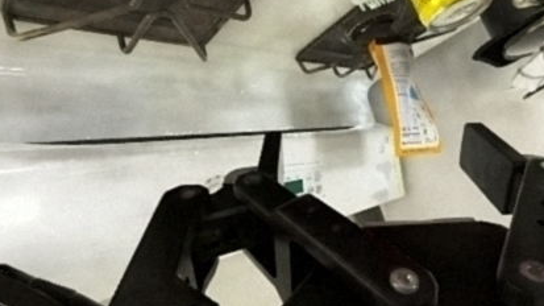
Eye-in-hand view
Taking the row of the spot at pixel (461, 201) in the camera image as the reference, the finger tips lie above it.
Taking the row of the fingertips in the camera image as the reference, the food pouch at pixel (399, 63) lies above it.
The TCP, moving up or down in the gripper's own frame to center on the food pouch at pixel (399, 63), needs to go 5.2 cm down.
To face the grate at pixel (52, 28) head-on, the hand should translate 25.1 cm to the left and 2.7 cm up.
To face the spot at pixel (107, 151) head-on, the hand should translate 23.2 cm to the left and 10.1 cm down.
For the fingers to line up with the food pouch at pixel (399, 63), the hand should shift 12.9 cm to the right.
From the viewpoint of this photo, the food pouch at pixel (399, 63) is 54.8 cm away.
